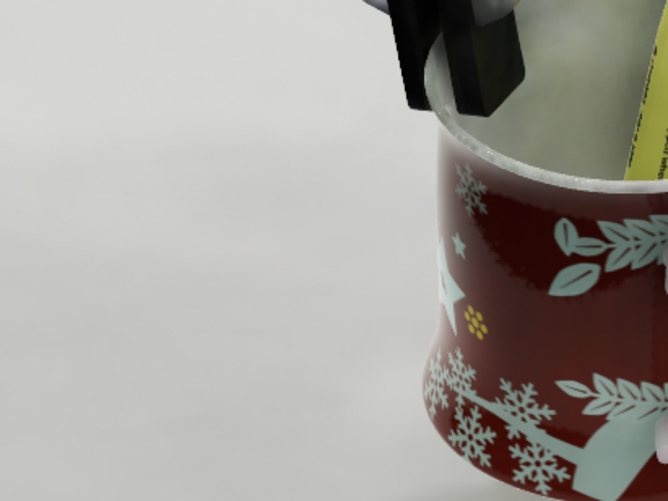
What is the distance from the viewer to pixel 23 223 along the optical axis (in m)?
1.50

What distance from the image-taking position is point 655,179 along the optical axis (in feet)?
4.37

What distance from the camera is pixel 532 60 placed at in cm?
134.2

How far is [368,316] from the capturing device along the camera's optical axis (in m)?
1.46

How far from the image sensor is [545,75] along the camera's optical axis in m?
1.35

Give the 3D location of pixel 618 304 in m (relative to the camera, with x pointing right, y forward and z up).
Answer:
(0.065, 1.286, -0.012)

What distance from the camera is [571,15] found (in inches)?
52.74

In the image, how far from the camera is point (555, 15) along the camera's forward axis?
133.8 cm

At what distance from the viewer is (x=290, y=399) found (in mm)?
1429

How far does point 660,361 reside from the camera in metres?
1.30

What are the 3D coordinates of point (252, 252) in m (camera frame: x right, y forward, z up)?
(-0.021, 1.484, -0.001)

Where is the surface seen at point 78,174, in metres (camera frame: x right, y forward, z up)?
(-0.069, 1.519, 0.020)

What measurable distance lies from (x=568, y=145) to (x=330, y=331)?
11.9 cm
